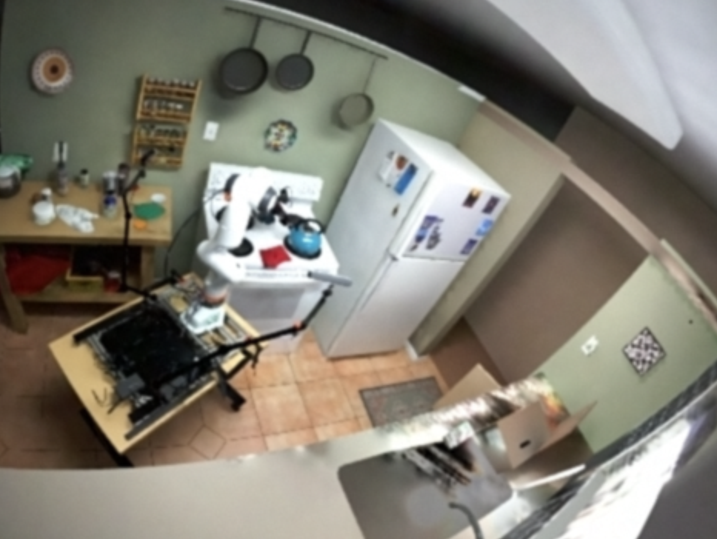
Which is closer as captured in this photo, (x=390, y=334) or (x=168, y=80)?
(x=168, y=80)

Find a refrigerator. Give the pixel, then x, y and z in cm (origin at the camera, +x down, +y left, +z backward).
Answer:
(380, 316), at (33.1, -15.8, -253.4)

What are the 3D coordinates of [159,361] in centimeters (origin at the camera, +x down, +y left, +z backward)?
(38.9, 85.1, -134.8)

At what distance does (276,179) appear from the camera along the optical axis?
221.3 cm

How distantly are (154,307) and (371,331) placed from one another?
5.136ft

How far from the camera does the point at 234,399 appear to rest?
2.033m

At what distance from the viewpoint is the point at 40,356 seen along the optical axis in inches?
65.65

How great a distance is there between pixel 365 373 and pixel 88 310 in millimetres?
2209

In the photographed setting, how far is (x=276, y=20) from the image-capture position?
5.106 feet

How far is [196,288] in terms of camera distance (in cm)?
174.7

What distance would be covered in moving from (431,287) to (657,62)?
2030 mm

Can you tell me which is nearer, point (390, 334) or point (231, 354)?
point (231, 354)

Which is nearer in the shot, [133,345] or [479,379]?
[133,345]

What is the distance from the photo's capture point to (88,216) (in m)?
1.562

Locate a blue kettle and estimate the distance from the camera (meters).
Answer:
[300, 242], 2.041 meters

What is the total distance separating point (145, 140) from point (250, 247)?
2.933 feet

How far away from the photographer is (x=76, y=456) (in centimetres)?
139.5

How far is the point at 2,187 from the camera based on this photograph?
127.9 centimetres

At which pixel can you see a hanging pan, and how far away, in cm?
(237, 71), 169.5 cm

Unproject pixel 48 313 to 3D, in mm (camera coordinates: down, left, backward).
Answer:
(302, 2214, -1899)
